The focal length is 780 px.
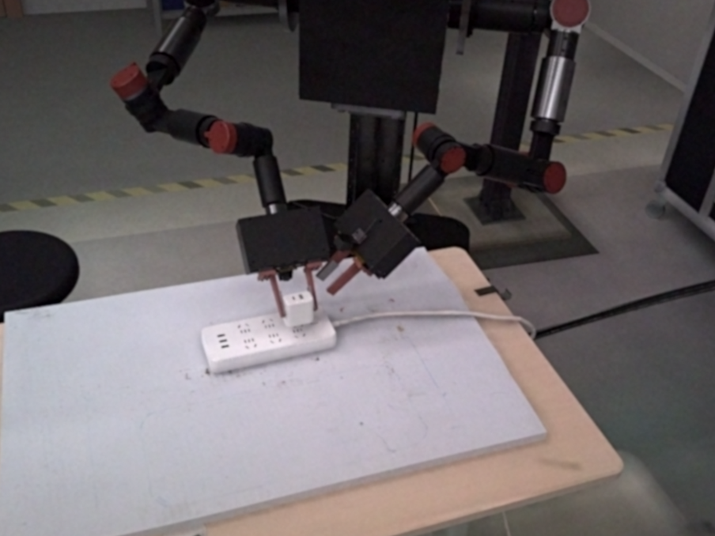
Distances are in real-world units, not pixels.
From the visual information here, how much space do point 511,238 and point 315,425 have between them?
168.3cm

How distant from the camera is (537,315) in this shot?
241.9 cm

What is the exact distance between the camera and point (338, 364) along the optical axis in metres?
1.295

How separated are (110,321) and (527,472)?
741 millimetres

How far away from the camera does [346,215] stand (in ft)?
4.446

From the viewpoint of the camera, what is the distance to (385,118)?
195.2 cm

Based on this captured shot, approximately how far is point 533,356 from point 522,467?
0.250 metres

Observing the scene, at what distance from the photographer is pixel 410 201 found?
129.7cm

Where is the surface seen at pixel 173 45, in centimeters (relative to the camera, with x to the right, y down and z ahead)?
(-35.9, -43.4, 152.1)

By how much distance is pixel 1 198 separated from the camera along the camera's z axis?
2.791 meters

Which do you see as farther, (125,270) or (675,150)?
(675,150)

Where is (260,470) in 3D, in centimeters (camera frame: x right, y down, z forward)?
(-13.9, 29.1, 111.5)

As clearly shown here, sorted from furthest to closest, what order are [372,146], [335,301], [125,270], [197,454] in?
[125,270], [372,146], [335,301], [197,454]

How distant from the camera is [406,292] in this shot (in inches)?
57.34

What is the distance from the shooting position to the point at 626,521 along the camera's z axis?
1.832 m

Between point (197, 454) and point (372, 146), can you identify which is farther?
point (372, 146)

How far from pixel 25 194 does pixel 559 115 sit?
6.821ft
